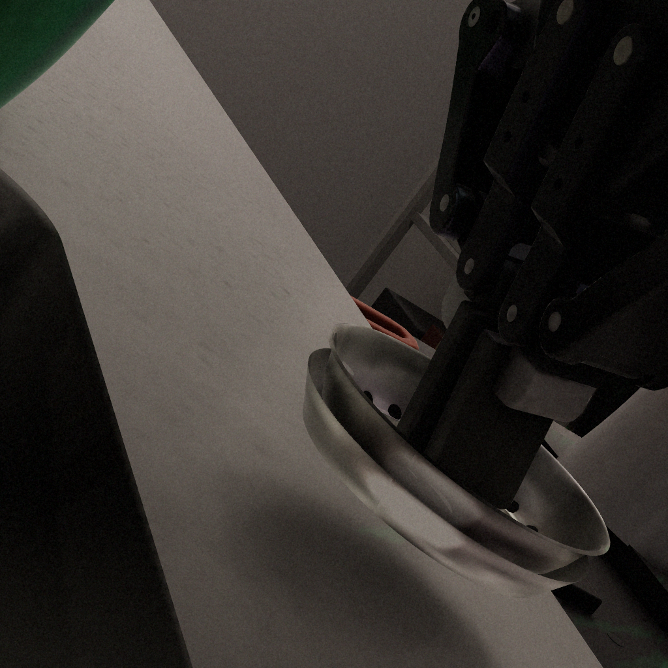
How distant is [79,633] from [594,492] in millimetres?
448

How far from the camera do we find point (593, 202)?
0.31 metres

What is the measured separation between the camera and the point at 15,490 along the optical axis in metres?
0.34

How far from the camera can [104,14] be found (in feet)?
2.62

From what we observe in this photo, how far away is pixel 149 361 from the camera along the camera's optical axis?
362 mm

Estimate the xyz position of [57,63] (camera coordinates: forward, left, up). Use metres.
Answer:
(0.602, 0.111, 0.108)

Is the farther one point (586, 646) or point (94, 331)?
point (586, 646)

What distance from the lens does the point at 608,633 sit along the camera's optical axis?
58.4 centimetres

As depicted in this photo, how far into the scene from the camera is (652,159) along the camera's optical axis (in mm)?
282

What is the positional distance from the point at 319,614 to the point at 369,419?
41 mm

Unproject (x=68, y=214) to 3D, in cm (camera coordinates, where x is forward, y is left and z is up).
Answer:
(42.6, 7.5, 3.4)

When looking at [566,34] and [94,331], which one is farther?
[94,331]

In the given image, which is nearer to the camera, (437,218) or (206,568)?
(206,568)

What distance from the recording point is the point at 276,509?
331 mm

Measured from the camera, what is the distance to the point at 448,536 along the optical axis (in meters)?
0.30

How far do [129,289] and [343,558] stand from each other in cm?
10.9

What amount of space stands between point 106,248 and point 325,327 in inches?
4.36
